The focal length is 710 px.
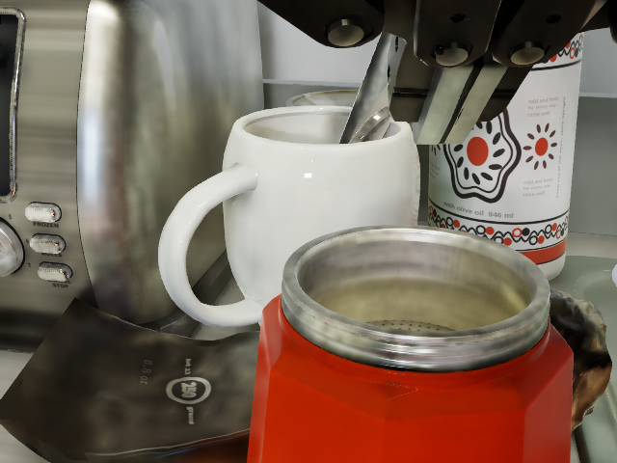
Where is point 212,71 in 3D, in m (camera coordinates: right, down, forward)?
(-0.055, -0.091, 0.406)

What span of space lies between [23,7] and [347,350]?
0.245 metres

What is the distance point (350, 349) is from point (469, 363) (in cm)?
2.7

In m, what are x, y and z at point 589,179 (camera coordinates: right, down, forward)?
(0.203, -0.037, 0.515)

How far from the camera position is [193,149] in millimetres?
382

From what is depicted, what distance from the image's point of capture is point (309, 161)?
31.5cm

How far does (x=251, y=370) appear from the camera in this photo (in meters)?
0.316

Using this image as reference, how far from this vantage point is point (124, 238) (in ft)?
1.080

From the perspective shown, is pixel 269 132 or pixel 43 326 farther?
pixel 269 132

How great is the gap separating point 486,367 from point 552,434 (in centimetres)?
3.5

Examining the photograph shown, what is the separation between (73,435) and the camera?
0.895 ft

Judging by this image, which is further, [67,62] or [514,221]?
[514,221]

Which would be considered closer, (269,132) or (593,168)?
(269,132)

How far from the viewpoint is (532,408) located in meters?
0.166

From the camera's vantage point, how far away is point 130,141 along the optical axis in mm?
322

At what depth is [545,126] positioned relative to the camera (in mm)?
400

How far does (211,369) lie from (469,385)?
0.591 feet
